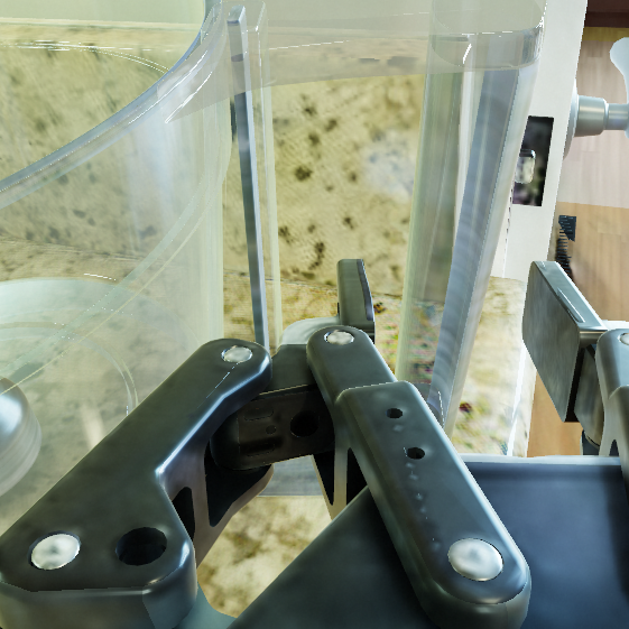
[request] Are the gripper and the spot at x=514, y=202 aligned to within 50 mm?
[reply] No.
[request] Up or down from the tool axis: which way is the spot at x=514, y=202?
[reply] down
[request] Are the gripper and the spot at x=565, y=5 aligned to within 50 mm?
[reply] No.
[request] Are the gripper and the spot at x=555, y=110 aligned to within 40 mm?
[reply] No.
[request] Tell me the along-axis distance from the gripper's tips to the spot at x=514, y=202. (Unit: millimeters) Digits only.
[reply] 233
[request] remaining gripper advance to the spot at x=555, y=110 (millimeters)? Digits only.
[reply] 216
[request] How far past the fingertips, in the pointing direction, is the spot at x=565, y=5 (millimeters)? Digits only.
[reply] 204
